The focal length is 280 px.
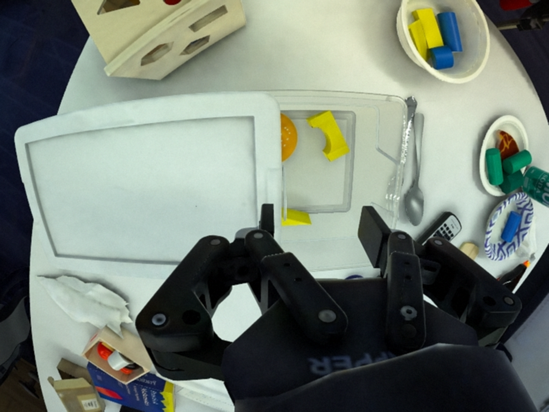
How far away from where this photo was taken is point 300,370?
6.2 cm

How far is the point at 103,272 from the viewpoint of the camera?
0.994 ft

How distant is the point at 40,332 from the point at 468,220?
3.573 ft

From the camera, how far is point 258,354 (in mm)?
67

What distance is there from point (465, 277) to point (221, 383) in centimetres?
62.0

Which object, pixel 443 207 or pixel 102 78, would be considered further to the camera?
pixel 443 207

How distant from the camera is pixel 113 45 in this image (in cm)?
19.8

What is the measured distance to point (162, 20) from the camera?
7.29 inches

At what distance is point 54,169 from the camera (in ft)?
0.835

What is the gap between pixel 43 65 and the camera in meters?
0.888

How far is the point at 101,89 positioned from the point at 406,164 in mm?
474

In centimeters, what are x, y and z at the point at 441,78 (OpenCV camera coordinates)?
(21.4, -16.3, 28.5)

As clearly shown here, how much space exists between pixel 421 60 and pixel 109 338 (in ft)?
2.330

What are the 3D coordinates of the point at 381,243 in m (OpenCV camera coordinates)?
(0.054, 0.019, 0.133)

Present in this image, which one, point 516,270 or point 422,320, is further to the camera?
point 516,270

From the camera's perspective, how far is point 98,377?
1.739 feet
